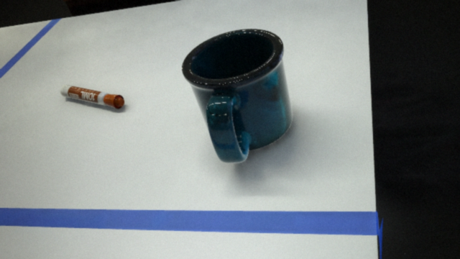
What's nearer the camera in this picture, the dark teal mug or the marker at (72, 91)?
the dark teal mug
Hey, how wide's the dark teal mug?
~9.3 centimeters
